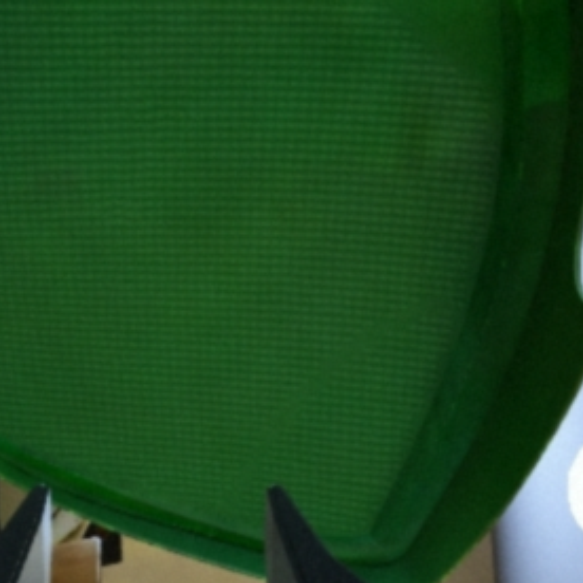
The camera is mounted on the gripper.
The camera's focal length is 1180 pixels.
Along the tool axis, the spot at <53, 497> sits beyond the tool tip by eighteen centimetres.
The fingertips would come level with the spot at <203, 277> after a forward move of sixteen centimetres.
With respect to the fingers, the spot at <53, 497> is located on the left.
